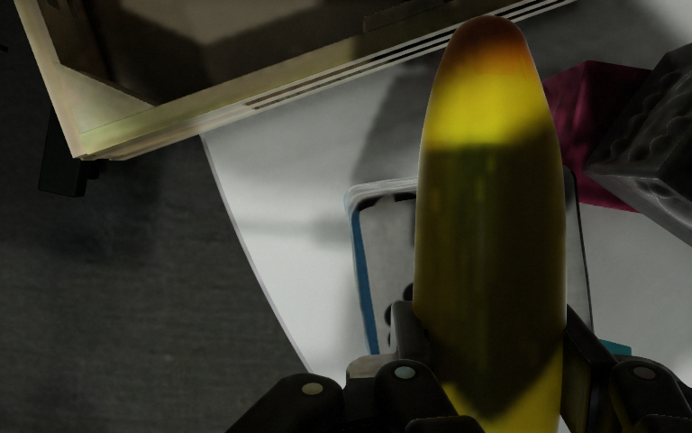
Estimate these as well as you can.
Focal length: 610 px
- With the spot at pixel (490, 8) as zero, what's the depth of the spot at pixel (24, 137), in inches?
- 31.4 in
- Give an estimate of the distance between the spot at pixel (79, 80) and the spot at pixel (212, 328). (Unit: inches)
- 33.7 in
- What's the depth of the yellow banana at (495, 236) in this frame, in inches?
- 5.5 in
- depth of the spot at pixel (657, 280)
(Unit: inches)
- 11.5 in
